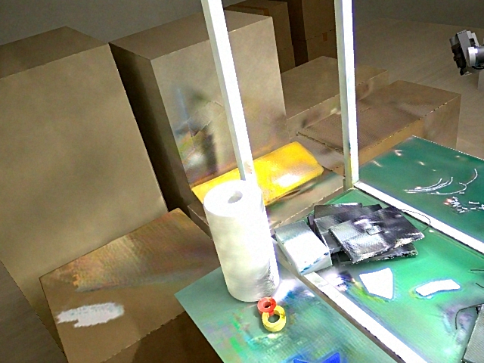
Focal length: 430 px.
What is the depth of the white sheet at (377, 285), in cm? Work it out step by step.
True span ≈ 7.2 cm
Edge pixels: (367, 288), (392, 282)
Span in the image = sqrt((392 - 367)^2 + (288 - 282)^2) = 26 px
Distance from the camera = focal length * true span / span in the image = 430 * 7.2 / 26 = 119.1 cm
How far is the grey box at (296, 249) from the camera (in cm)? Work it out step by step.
True span ≈ 11.4 cm
Edge pixels: (286, 257), (317, 237)
Span in the image = sqrt((317 - 286)^2 + (257 - 237)^2) = 37 px
Distance from the camera = focal length * true span / span in the image = 430 * 11.4 / 37 = 132.5 cm
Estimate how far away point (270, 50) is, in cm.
197.0
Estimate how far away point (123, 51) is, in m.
1.930
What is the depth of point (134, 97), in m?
2.127
